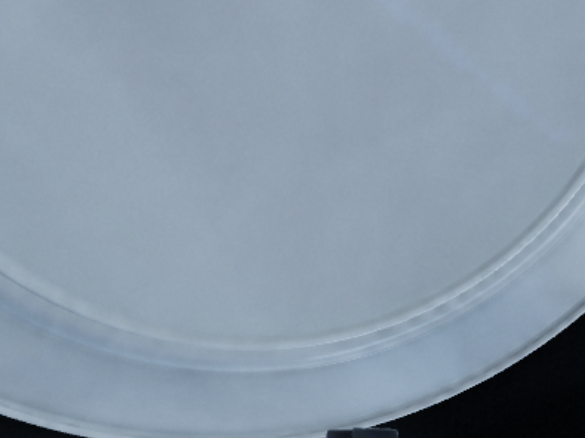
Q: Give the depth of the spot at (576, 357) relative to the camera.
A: The spot at (576, 357) lies at roughly 16.9 centimeters from the camera.
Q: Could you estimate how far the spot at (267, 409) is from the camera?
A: The distance between the lens and the spot at (267, 409) is 15.6 centimeters.
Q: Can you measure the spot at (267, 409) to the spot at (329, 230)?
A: Between the spot at (267, 409) and the spot at (329, 230), the distance is 4.7 centimeters.
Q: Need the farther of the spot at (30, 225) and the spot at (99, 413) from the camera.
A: Of the spot at (30, 225) and the spot at (99, 413), the camera is farther from the spot at (99, 413).
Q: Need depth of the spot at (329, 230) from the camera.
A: The spot at (329, 230) sits 13.0 centimeters from the camera.
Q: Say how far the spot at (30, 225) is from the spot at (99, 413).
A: The actual distance between the spot at (30, 225) and the spot at (99, 413) is close to 4.8 centimeters.
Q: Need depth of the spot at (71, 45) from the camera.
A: By my estimate, the spot at (71, 45) is 11.2 centimeters from the camera.
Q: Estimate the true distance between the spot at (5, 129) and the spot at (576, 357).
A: Going straight from the spot at (5, 129) to the spot at (576, 357) covers 12.9 centimeters.
